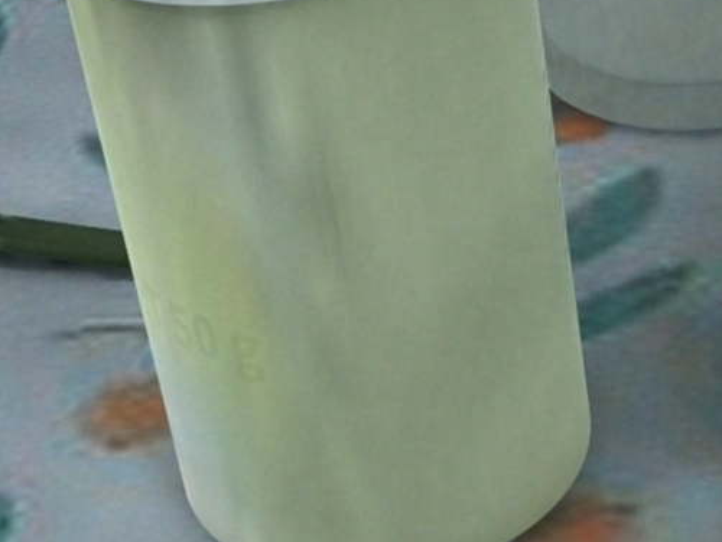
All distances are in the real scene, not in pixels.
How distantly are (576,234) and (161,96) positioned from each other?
0.150 metres

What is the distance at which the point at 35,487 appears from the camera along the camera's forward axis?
447mm

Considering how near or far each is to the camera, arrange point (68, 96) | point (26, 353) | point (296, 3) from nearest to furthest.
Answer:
point (296, 3) → point (26, 353) → point (68, 96)

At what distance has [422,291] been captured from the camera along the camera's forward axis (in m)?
0.378

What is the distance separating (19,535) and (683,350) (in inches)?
5.18

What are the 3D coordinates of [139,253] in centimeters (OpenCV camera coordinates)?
(-3.7, -0.3, 39.4)

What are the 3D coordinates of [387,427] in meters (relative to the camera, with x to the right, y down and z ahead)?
(0.004, 0.026, 0.391)

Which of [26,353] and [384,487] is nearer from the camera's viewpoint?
[384,487]

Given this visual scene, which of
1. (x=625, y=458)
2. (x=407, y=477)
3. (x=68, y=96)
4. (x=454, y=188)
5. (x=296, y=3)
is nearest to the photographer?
(x=296, y=3)

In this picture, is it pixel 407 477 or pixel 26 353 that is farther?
pixel 26 353

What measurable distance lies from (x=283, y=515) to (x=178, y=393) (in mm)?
28

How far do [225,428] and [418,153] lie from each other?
0.066 meters

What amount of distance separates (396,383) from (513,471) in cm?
3.3

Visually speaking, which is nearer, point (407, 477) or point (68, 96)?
point (407, 477)

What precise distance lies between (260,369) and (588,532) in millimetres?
69

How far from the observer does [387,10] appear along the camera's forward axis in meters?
0.350

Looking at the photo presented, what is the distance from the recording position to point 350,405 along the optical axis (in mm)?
388

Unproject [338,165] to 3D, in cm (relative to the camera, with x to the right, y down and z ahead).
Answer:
(-0.3, -1.6, 36.2)

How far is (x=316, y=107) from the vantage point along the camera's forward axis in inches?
14.02

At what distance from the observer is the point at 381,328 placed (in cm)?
38.0

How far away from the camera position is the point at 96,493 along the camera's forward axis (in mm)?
443

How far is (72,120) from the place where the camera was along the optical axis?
560 mm

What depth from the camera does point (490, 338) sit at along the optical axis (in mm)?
390
